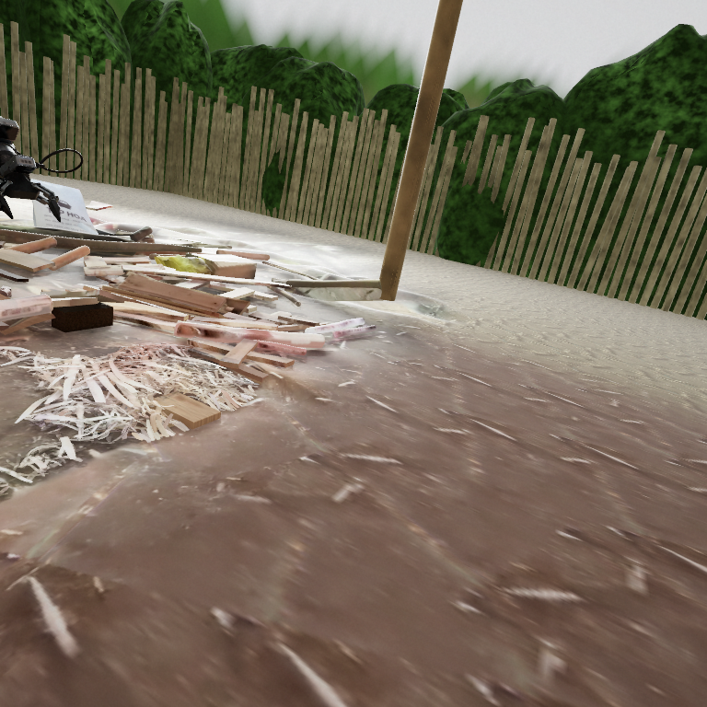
- camera range to the light brown wood block near 183,403: 0.83 m
- the spot at pixel 8,160 camera distance: 1.08 m
- the spot at pixel 130,350 compared to the spot at pixel 76,204, nearer: the spot at pixel 130,350
- shallower of the spot at pixel 241,304 and the spot at pixel 26,237: the spot at pixel 241,304
- the spot at pixel 273,286 depth value: 1.86 m
